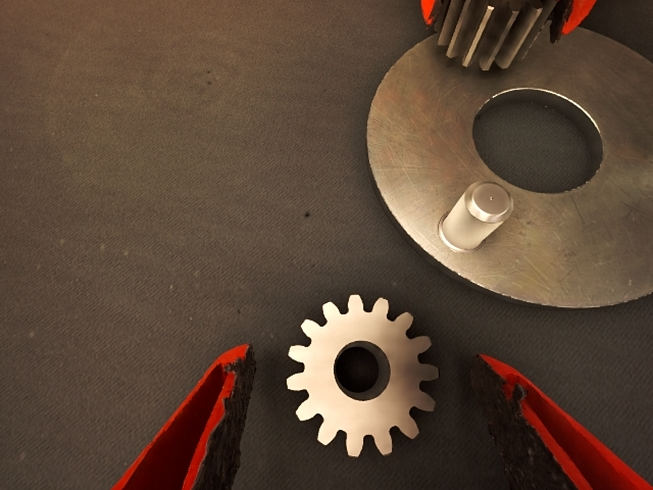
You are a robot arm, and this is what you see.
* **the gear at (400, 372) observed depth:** 92 mm.
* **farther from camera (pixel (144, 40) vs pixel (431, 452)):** Pixel (144, 40).
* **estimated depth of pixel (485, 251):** 121 mm.
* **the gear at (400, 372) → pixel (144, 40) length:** 199 mm.
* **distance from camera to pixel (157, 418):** 114 mm.
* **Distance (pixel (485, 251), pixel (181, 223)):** 118 mm.
